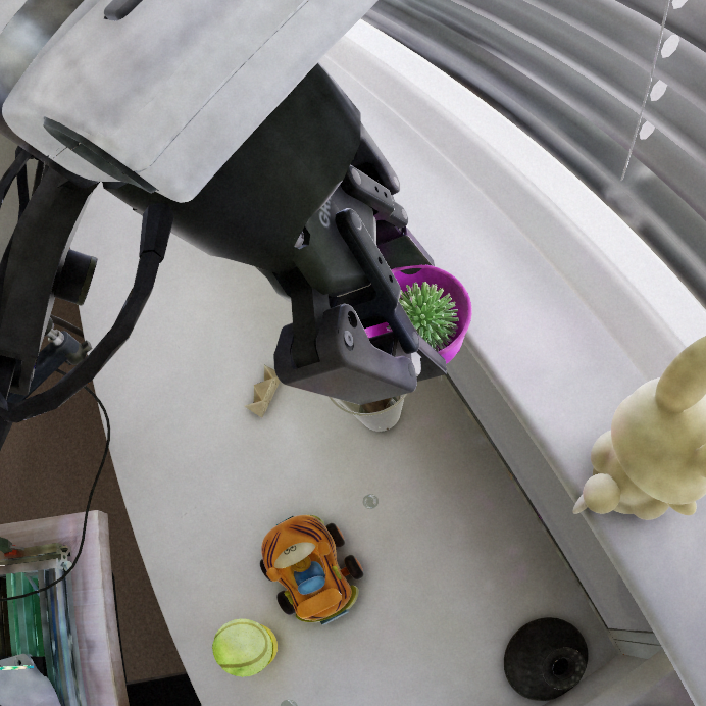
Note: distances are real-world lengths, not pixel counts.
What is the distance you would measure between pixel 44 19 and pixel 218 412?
1.992 ft

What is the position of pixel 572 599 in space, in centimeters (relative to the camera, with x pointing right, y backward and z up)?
(24.3, -47.0, -26.8)

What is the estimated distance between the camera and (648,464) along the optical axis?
18.8 centimetres

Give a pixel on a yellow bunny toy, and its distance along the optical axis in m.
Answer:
(697, 449), 0.168 m

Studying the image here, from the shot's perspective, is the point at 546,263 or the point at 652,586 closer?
the point at 652,586

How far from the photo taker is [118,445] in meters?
0.655

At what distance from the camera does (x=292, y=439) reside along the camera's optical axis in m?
0.618

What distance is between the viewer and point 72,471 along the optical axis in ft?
5.331

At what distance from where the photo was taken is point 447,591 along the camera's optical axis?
501mm

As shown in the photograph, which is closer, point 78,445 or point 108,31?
point 108,31

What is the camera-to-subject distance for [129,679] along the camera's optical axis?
1.241m

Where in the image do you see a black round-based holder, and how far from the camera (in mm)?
(535, 662), 425 mm

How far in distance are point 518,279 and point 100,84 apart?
312mm

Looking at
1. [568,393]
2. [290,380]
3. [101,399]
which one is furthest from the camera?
[101,399]

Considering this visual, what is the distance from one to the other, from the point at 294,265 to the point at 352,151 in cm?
4.2

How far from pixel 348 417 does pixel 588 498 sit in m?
0.408

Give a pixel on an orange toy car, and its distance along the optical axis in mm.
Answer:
(308,551), 482 mm

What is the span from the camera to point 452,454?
57.5cm

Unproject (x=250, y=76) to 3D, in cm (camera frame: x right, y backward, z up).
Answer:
(-1.5, -6.7, 4.2)

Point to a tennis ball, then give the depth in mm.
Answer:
[247,637], 440 mm

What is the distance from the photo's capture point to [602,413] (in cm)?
28.2
